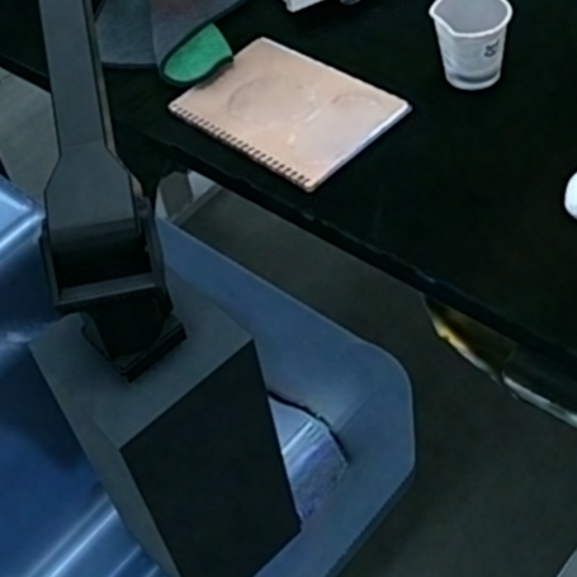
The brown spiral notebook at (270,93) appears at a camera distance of 36.6 in.
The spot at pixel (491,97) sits 35.2 in from the camera.
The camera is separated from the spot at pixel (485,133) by 34.0 in.
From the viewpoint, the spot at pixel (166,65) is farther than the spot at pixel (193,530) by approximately 5.1 in.
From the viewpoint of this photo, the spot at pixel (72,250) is 25.8 in away.
